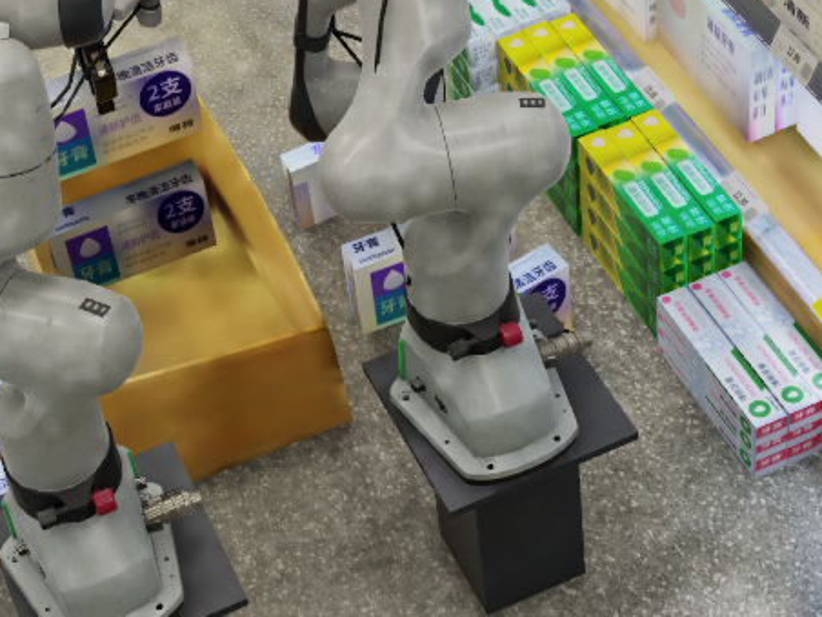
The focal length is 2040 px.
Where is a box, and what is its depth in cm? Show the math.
Position in the image: (86, 242)
Endpoints: (50, 258), (207, 200)
Apparent size = √((207 − 50)² + (258 − 200)²) = 167 px
Physical size ≈ 23.2 cm
Depth = focal length × physical size / apparent size = 2040 × 23.2 / 167 = 283.4 cm
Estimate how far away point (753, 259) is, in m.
2.596
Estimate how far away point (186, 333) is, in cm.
279.8
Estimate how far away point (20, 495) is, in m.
2.085
